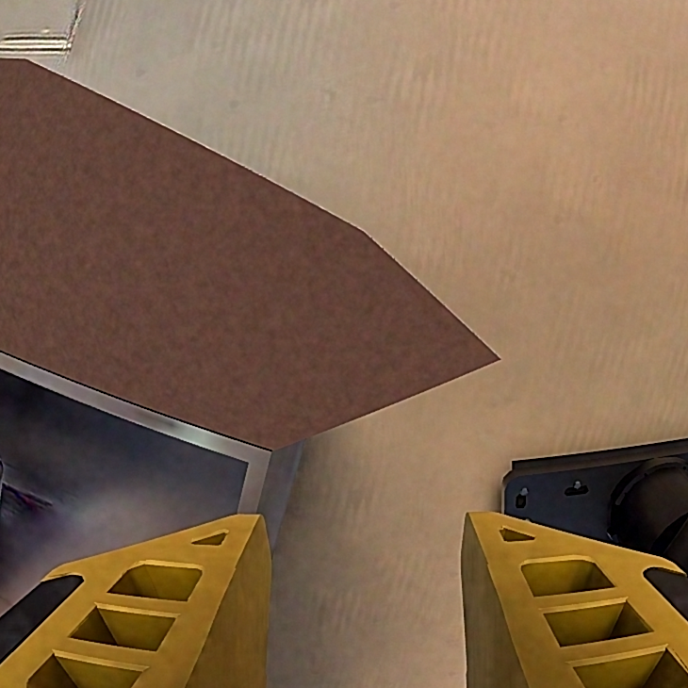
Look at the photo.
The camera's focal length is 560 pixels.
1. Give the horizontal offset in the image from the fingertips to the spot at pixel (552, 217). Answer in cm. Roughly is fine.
My estimate is 11 cm to the right.
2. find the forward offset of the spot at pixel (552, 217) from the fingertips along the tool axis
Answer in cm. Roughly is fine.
That'd be 24 cm.
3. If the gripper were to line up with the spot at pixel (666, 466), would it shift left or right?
Should be right.
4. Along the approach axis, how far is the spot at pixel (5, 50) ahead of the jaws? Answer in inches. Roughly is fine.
That'd be 11 in.
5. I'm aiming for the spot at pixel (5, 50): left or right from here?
That's left.
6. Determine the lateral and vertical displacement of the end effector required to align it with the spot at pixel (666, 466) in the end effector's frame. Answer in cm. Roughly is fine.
It's 18 cm to the right and 13 cm down in the gripper's frame.
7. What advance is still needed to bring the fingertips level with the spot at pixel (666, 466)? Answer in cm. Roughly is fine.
The spot at pixel (666, 466) is 16 cm ahead.
